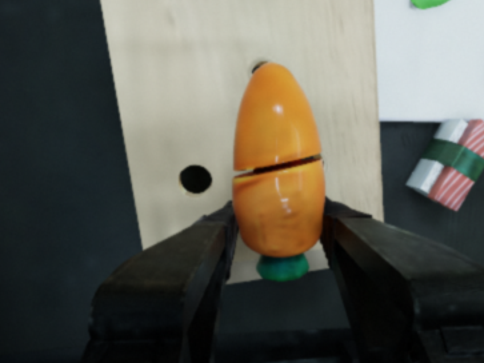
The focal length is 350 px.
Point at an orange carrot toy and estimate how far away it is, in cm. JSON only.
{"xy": [290, 226], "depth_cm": 12.0}
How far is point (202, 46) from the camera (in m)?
0.17
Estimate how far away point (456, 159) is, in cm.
29.2
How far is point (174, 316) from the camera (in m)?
0.07
